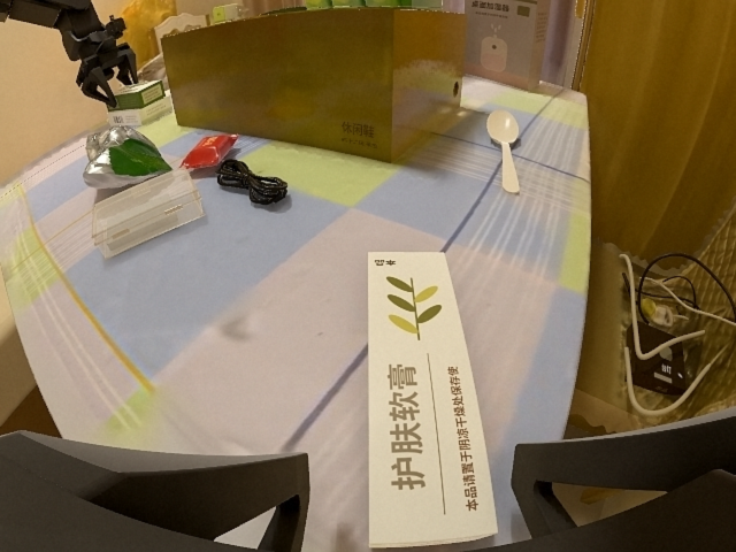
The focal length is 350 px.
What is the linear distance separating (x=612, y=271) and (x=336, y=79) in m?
0.69

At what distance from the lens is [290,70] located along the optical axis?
0.28 meters

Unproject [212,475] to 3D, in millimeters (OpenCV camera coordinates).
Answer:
(-19, 24, 34)

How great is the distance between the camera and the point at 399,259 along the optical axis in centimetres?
16.2

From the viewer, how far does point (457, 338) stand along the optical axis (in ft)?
0.42

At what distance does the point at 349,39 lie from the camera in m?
0.24

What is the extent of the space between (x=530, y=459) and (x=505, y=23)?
0.64 meters

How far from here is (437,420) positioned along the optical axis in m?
0.10

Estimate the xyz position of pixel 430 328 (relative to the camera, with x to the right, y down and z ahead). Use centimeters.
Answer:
(2.4, 2.0, 13.2)

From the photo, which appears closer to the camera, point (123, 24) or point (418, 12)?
point (418, 12)

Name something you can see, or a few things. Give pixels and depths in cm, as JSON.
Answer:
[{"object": "clear plastic case", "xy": [119, 216], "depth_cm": 20.0}, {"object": "cream plastic spoon", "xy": [504, 135], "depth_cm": 34.0}, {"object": "brown cardboard box", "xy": [258, 77], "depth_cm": 30.1}, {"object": "green white spray carton", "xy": [142, 98], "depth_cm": 41.5}, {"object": "long white ointment carton", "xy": [449, 500], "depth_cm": 8.5}, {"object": "silver green foil bag", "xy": [124, 162], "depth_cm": 25.0}]

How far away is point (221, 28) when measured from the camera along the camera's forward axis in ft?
0.92

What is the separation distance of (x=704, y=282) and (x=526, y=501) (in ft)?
2.54

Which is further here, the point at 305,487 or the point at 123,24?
the point at 123,24

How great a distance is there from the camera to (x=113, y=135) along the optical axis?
260mm

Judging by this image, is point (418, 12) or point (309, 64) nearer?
point (418, 12)

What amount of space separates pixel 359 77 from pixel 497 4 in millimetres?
416

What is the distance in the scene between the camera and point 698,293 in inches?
19.43
